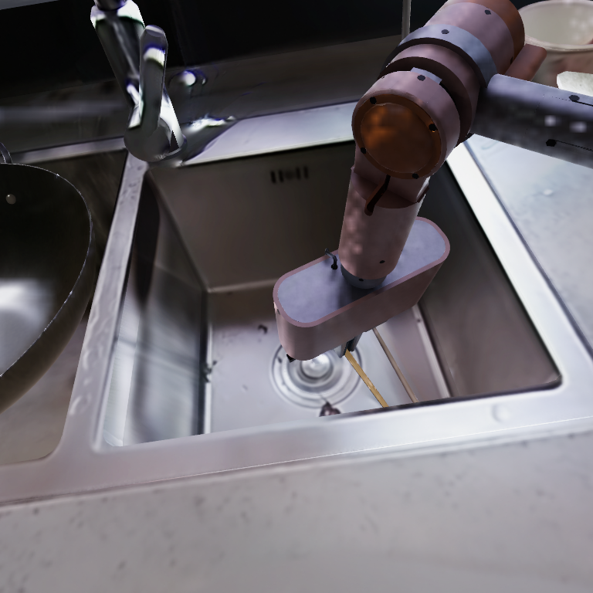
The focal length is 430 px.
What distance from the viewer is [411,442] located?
26.5 cm

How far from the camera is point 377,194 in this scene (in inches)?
10.09

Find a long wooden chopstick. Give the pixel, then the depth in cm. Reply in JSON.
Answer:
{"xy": [357, 367], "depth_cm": 46.1}

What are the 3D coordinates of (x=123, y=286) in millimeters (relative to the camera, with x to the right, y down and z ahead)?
(-147, -8, 368)

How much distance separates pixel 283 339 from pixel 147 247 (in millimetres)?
178

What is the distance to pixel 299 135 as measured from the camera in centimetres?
47.9

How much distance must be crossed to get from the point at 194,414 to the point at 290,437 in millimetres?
244

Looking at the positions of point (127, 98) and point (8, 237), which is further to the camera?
point (8, 237)

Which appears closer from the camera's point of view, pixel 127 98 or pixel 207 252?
pixel 127 98

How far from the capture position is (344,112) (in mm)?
498

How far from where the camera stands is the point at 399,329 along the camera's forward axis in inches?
21.83

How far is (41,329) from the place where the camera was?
0.464 m

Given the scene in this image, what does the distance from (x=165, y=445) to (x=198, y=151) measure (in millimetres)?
328

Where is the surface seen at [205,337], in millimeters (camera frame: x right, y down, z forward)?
(-121, 54, 571)

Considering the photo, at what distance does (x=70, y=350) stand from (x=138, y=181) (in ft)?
0.897

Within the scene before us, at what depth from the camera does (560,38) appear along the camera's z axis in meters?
0.494

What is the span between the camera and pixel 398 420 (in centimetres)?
27.4

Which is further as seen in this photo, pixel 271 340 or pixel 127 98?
pixel 271 340
